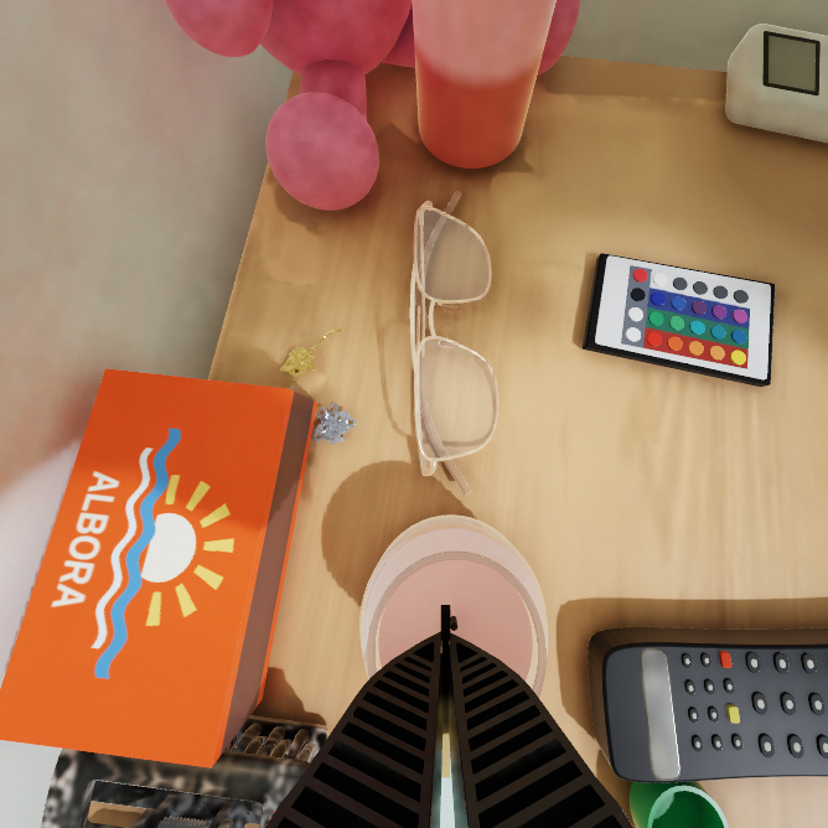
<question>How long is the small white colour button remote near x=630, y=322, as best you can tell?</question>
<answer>That's around 93 millimeters.</answer>
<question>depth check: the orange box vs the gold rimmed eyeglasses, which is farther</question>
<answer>The gold rimmed eyeglasses is further.</answer>
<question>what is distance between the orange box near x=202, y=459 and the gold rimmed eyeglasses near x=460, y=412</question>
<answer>Around 108 millimeters.</answer>
